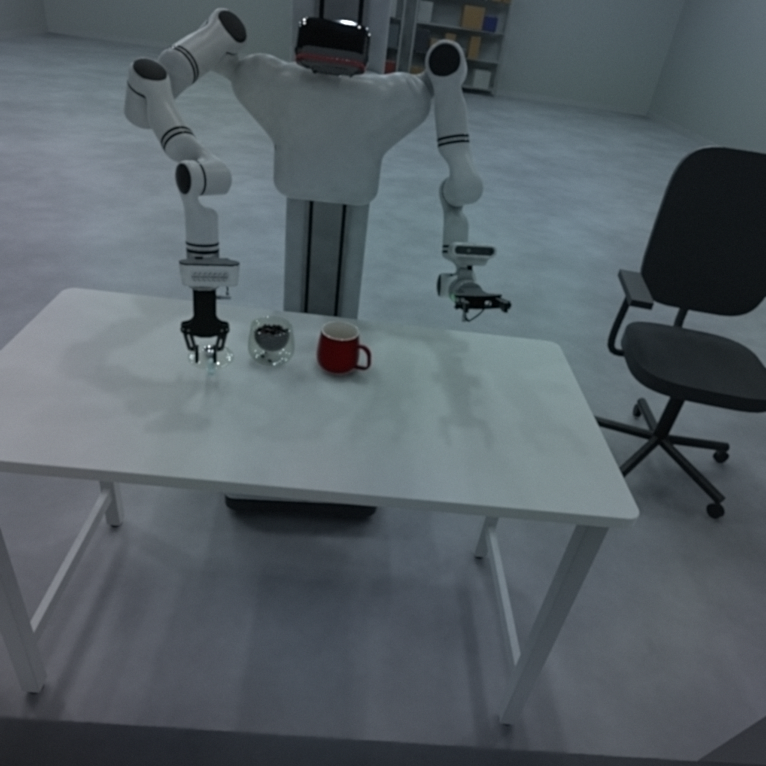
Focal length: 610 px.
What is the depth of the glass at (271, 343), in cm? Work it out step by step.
Physical size ≈ 11.1 cm
Endpoints: (271, 315), (271, 366)
Size in the image = 366 - 315 = 51 px
Distance from the camera = focal length · physical size / size in the image = 610 · 11.1 / 51 = 132.8 cm
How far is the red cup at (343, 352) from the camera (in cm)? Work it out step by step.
Physical size ≈ 11.3 cm
Endpoints: (343, 321), (343, 374)
Size in the image = 374 - 321 = 53 px
Distance from the camera = focal length · physical size / size in the image = 610 · 11.3 / 53 = 130.1 cm
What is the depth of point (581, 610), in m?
1.753
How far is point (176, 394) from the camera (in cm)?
114.1
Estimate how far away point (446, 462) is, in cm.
107.7
